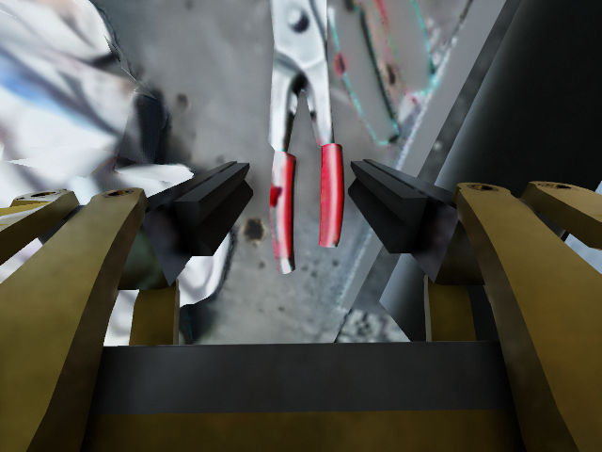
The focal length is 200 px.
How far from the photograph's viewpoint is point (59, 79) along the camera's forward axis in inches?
3.76

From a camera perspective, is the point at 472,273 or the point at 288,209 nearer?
the point at 472,273

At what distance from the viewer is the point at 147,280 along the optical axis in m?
0.054

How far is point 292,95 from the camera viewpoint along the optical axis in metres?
0.117

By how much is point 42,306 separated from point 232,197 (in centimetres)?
8.4

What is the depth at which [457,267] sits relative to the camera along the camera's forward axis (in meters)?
0.053

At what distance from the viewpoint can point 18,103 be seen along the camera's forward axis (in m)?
0.084

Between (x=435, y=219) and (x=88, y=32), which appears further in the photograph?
(x=88, y=32)

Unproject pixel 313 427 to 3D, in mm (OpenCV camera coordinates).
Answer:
(1, 14, 14)

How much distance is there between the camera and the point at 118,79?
11.3 cm

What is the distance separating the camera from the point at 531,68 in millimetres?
97

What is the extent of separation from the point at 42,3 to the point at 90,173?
9.2cm

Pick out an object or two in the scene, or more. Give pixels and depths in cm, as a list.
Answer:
- red handled tin snips (307, 31): 11.2 cm

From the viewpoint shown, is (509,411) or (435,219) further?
(435,219)

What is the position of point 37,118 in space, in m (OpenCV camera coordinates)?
(-0.117, -0.048, 0.088)

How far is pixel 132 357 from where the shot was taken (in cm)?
1.8

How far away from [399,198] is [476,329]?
68 mm

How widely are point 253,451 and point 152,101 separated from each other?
0.156 metres
